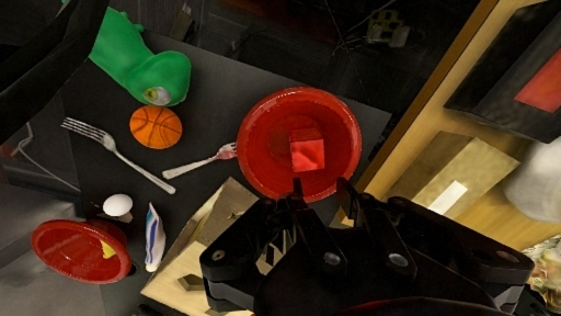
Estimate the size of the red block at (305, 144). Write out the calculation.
Physical span: about 6.5 cm
Opposite edges: (304, 128), (309, 170)
Apparent span = sqrt((309 - 304)^2 + (170 - 128)^2) = 42 px
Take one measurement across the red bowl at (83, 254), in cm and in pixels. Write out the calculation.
Physical span: about 17.4 cm
Opposite edges: (34, 251), (126, 251)
Apparent span = 126 - 34 = 92 px
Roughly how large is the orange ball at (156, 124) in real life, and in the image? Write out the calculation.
Physical span: about 5.6 cm
Opposite edges: (156, 106), (156, 148)
Apparent span = 148 - 106 = 42 px
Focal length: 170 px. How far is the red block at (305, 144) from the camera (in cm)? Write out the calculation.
Depth = focal length * physical span / apparent span = 170 * 6.5 / 42 = 26.3 cm
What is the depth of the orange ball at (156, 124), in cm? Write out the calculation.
Depth = focal length * physical span / apparent span = 170 * 5.6 / 42 = 22.7 cm
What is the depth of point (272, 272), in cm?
7.0
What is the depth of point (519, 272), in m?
0.066
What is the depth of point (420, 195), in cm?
25.4
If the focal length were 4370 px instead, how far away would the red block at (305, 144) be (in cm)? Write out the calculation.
Depth = focal length * physical span / apparent span = 4370 * 6.5 / 42 = 676.3 cm
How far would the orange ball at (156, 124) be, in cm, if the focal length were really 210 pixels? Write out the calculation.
Depth = focal length * physical span / apparent span = 210 * 5.6 / 42 = 28.0 cm
